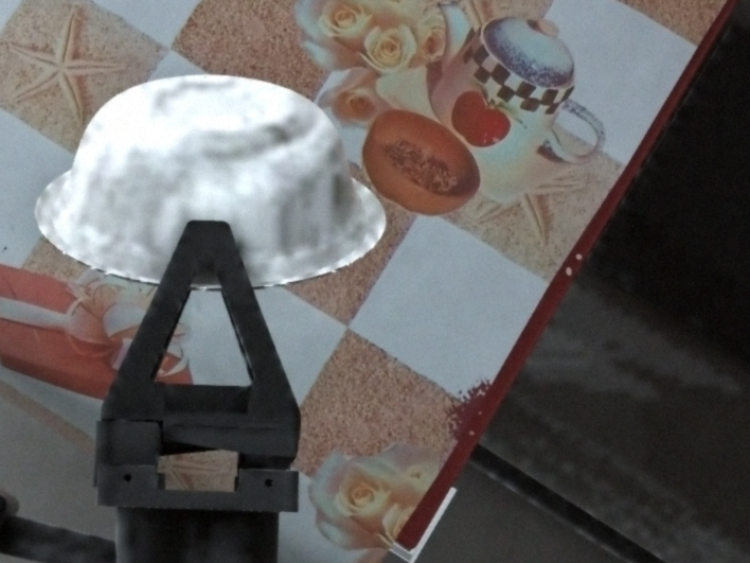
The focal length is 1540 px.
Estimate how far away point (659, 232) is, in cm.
104.5
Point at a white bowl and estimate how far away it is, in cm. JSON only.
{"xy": [280, 210], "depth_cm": 55.3}
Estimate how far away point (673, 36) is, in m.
0.691
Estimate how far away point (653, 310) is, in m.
1.046
